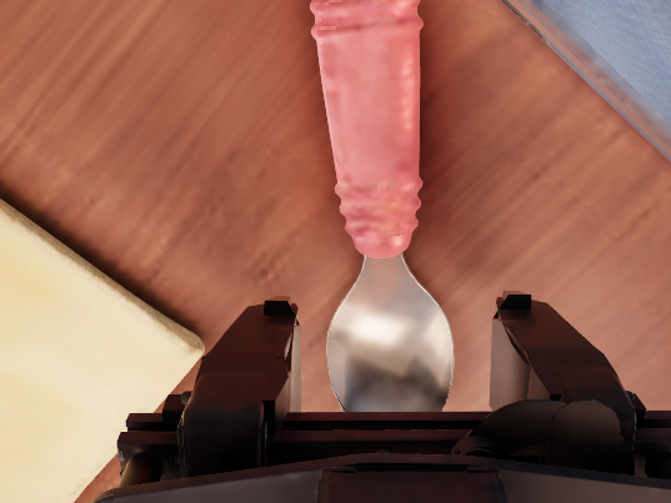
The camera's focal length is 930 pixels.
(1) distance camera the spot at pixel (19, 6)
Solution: Approx. 207 millimeters
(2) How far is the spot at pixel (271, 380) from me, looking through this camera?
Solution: Approx. 167 millimeters
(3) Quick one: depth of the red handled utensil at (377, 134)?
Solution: Approx. 199 millimeters
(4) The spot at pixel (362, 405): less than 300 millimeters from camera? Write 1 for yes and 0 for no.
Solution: 1
